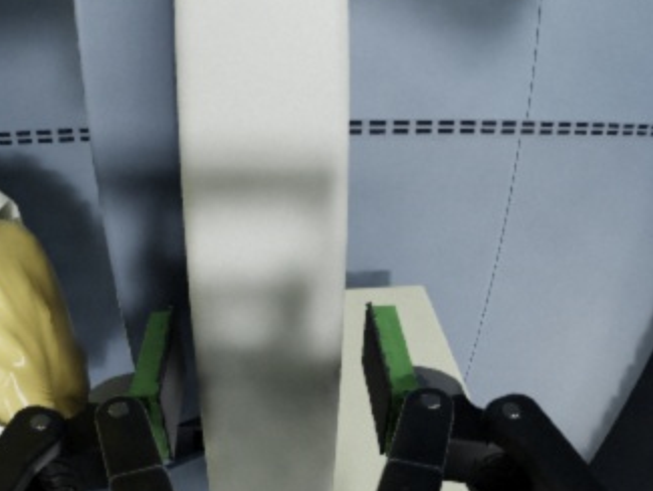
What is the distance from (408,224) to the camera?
592 millimetres

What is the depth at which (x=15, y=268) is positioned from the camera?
0.243m

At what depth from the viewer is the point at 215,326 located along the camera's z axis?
13.1 centimetres

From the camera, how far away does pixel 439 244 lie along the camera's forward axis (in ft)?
2.008

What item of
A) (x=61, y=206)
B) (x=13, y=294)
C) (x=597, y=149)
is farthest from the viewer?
(x=597, y=149)

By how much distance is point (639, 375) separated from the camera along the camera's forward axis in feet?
2.726

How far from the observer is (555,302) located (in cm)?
69.3

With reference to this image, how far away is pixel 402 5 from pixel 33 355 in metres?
0.422

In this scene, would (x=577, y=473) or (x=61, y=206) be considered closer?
(x=577, y=473)

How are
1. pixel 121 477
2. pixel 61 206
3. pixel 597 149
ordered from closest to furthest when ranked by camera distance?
pixel 121 477, pixel 61 206, pixel 597 149

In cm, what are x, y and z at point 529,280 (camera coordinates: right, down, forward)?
(26.9, 5.1, 66.3)

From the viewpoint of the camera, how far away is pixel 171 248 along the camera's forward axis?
16.1 centimetres

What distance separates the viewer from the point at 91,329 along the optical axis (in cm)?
62.3

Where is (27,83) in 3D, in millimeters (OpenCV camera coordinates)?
(-297, -156, 443)

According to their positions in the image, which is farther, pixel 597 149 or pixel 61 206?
pixel 597 149

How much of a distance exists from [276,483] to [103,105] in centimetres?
12.4

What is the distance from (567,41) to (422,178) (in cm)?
22.0

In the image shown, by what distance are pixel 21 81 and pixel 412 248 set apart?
0.468m

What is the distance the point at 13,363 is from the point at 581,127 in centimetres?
59.4

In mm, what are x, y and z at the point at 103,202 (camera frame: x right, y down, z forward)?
(-64, -12, 141)

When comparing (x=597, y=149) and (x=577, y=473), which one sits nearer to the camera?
(x=577, y=473)

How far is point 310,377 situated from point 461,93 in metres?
0.437

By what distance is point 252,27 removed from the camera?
106mm
